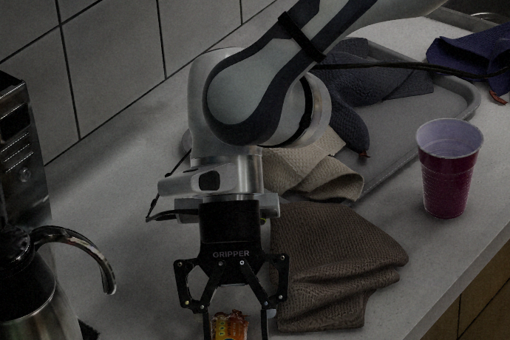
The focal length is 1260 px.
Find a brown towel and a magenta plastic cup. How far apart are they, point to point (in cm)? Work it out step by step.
Brown towel: pixel (345, 272), depth ≈ 161.1 cm
Magenta plastic cup: pixel (452, 177), depth ≈ 168.7 cm
Difference in the image plane ≈ 19.2 cm
Depth difference = 168.7 − 161.1 = 7.6 cm
Total distance = √(difference in the image plane² + depth difference²) = √(19.2² + 7.6²) = 20.6 cm
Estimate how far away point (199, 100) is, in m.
1.51
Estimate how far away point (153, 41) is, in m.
1.97
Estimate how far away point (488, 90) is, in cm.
198.6
